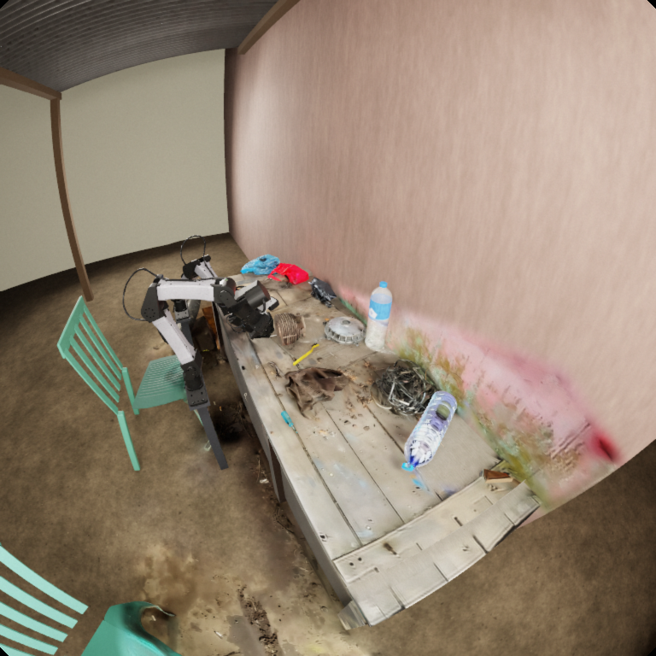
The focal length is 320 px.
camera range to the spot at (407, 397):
1.11m
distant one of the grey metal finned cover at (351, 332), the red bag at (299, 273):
the red bag
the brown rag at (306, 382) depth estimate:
1.15m
